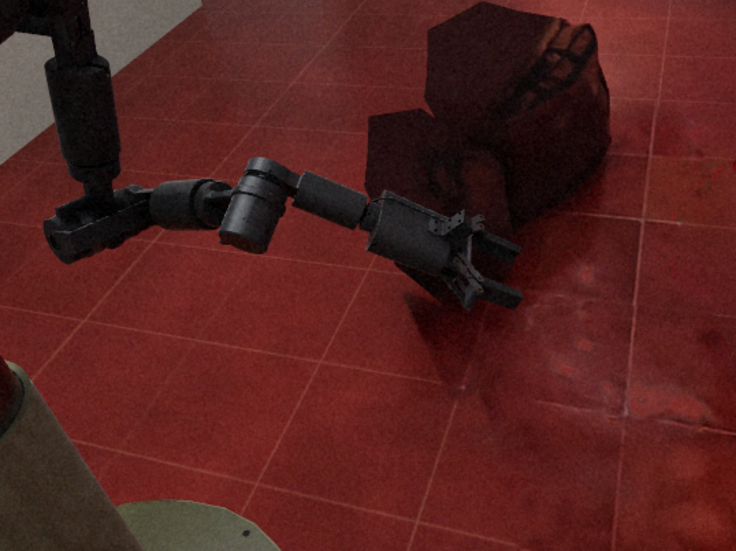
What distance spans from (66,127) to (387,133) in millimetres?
1145

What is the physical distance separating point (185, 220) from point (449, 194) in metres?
1.129

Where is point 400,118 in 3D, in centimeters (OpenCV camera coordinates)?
(8.9, -42.9, 198.3)

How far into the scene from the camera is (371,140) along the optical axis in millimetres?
1907

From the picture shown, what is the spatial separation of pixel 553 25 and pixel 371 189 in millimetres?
921

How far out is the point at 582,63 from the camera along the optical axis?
227.8 cm

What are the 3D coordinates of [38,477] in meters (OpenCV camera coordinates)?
(-0.331, 0.204, 0.739)

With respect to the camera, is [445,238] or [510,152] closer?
[445,238]

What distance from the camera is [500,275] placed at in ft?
7.025

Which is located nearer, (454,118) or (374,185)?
(374,185)

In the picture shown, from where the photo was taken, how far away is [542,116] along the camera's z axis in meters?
2.177

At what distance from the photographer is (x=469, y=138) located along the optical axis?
2.150m

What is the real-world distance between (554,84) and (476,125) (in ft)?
0.940

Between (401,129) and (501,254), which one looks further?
(401,129)

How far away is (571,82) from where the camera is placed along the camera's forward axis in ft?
7.263

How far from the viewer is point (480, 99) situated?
211.5 centimetres

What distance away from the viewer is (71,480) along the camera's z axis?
78.9cm
